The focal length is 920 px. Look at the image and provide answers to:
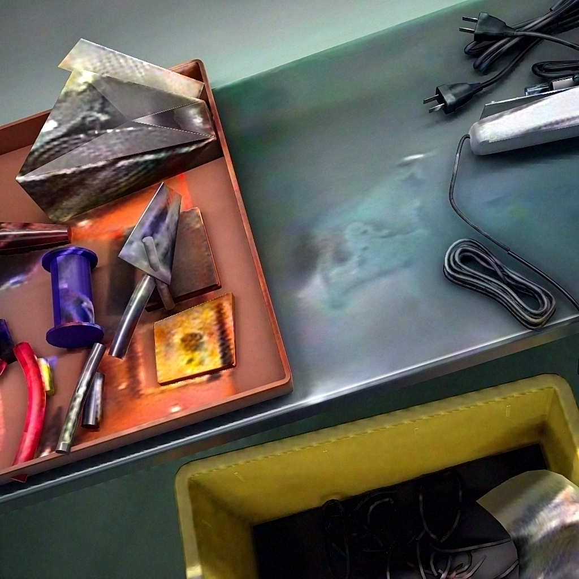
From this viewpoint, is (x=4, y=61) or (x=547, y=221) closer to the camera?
(x=547, y=221)

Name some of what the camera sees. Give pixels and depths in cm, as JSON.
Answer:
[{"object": "black power cord", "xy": [450, 93], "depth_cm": 89.9}, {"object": "blue spool", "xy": [63, 266], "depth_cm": 88.1}, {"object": "yellow square slab", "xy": [185, 338], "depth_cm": 86.5}, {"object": "coiled black cable", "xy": [513, 302], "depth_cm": 81.1}, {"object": "red curved handle", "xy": [34, 400], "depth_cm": 85.8}, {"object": "dark angular block", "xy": [93, 121], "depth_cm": 89.5}]

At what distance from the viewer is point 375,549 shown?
1.329 meters

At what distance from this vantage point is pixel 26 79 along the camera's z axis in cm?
107.3

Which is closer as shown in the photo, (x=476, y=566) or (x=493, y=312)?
(x=493, y=312)

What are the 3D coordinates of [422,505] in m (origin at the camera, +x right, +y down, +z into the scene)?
(0.194, 0.315, 1.337)

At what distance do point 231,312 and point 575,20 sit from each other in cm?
45.6

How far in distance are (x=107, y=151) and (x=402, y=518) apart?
2.409 feet

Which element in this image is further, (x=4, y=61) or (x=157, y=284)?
(x=4, y=61)

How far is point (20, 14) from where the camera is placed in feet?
3.665

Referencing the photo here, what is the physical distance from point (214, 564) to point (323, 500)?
26.9cm

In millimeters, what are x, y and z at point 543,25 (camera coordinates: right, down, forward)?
(254, -264, 918)

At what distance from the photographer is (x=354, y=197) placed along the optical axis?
90.8cm

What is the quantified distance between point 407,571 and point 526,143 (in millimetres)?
709

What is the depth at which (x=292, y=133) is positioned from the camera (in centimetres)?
95.3

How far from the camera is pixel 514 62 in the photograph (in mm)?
926

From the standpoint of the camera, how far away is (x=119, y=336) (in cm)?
83.6

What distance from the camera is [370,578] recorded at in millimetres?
1343
